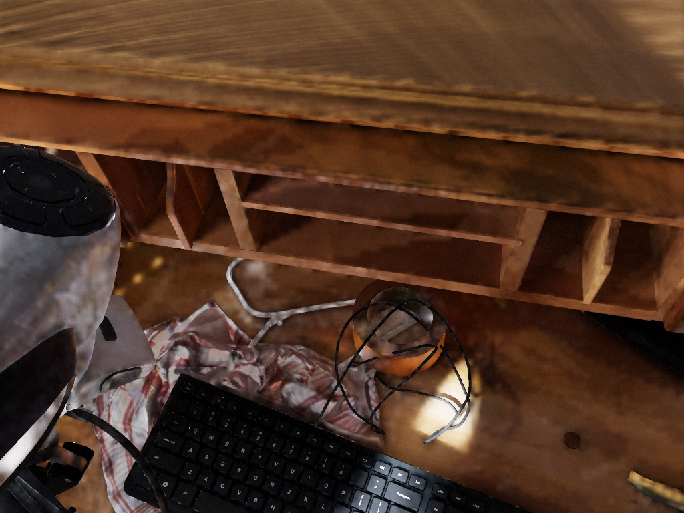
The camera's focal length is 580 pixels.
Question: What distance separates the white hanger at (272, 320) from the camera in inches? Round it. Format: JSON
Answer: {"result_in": 29}

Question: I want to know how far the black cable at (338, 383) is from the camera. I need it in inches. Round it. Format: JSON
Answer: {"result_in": 25}

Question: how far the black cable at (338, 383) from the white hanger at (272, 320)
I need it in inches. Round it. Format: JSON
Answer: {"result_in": 6}

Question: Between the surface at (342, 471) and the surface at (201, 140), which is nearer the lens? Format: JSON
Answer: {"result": "surface at (201, 140)"}

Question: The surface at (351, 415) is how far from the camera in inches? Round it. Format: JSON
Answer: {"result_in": 26}

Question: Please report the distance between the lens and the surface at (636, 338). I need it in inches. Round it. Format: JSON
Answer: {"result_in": 27}

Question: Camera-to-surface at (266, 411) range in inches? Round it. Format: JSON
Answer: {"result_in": 25}

